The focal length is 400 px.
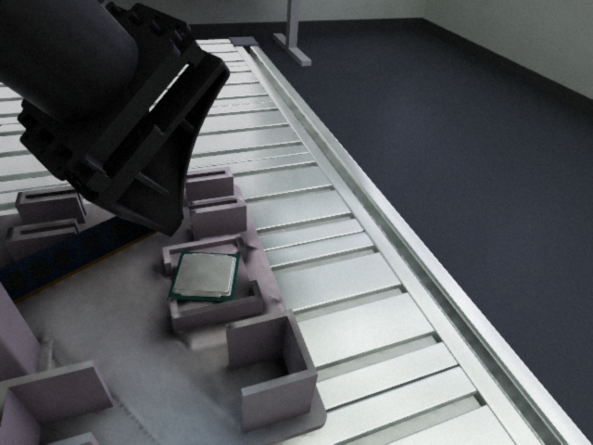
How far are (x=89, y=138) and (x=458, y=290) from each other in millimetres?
243

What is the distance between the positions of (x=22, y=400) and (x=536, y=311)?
4.511 ft

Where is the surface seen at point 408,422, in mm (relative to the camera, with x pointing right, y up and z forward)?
(59, -105, 210)

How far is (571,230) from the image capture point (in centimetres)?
154.7

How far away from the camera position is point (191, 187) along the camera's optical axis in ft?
0.996

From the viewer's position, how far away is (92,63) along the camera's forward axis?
0.571 ft

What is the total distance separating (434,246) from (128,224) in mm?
1304

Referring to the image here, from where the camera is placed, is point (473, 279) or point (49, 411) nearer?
point (49, 411)

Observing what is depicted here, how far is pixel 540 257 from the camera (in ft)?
4.652

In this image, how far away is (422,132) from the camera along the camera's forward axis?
2078 millimetres

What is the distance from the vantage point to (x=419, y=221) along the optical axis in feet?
4.993

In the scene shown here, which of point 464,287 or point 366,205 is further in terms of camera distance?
point 464,287

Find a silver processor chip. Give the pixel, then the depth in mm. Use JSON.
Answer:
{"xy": [209, 275], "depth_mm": 247}

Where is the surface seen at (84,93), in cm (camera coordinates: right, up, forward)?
(-9.5, 5.8, 17.9)

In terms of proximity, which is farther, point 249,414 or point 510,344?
point 510,344

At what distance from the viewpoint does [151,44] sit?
197mm

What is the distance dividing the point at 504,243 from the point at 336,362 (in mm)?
1435

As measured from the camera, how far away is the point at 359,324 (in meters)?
0.249
